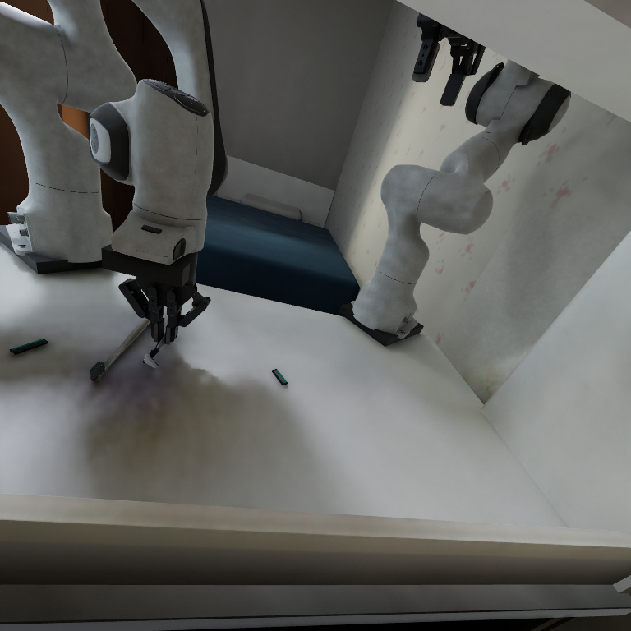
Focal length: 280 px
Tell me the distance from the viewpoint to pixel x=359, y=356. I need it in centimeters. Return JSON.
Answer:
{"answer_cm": 64.3}
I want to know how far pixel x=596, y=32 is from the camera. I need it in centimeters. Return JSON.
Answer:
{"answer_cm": 22.5}
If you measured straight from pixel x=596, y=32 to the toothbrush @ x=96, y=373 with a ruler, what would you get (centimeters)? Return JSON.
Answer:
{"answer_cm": 62.7}
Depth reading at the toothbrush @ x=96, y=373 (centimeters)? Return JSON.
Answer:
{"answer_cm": 38.4}
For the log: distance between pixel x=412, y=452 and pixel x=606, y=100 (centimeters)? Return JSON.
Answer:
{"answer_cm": 50.5}
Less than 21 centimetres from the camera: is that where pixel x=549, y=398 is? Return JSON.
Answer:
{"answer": false}
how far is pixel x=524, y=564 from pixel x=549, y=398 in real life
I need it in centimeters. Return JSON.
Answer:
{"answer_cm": 28.5}
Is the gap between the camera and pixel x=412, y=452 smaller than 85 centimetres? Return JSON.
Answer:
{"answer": true}
